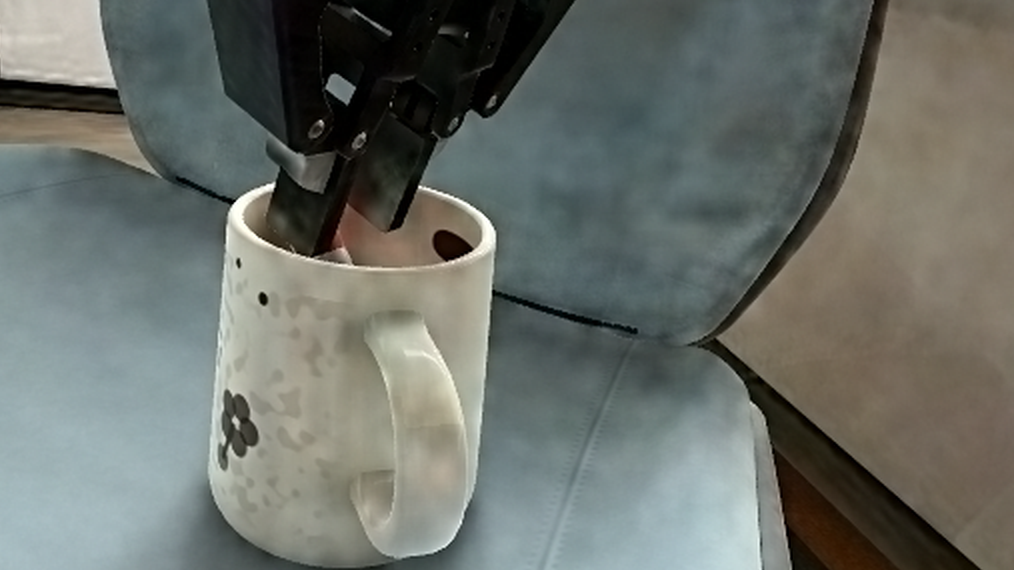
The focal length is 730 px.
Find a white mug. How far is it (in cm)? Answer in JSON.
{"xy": [341, 355], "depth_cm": 20.8}
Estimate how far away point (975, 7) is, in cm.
104.2
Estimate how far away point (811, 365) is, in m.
1.286
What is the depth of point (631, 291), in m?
0.419
